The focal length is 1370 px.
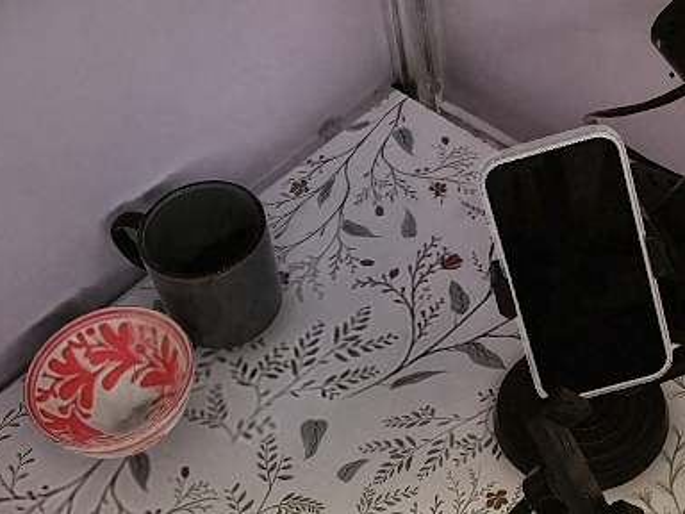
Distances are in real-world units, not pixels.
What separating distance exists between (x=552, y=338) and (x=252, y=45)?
408 mm

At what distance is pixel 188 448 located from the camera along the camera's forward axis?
0.94m

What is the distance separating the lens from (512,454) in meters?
0.88

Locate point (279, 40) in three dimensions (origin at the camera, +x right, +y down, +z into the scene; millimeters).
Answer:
(-49, -167, 1054)

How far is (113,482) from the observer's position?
3.043 ft

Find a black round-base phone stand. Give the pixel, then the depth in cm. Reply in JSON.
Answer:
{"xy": [559, 450], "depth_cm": 63.4}

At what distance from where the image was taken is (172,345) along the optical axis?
93.4cm

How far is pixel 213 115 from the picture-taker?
3.427 feet

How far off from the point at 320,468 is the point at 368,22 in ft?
1.29

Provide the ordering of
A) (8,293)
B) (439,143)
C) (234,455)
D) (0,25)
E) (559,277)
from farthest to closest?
(439,143) > (8,293) > (234,455) > (0,25) > (559,277)

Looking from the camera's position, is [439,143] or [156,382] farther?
[439,143]

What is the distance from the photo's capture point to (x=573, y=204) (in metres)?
0.70

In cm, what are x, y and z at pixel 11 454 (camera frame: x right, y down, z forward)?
(-23.0, 13.7, 95.6)

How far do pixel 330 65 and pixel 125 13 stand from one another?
22.6cm

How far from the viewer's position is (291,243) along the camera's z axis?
1.04m

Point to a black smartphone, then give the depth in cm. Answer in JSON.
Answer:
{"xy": [584, 304], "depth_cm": 72.3}

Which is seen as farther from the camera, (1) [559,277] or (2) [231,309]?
(2) [231,309]

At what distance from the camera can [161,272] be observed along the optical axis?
0.92 metres

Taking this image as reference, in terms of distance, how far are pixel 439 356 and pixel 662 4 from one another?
0.28m
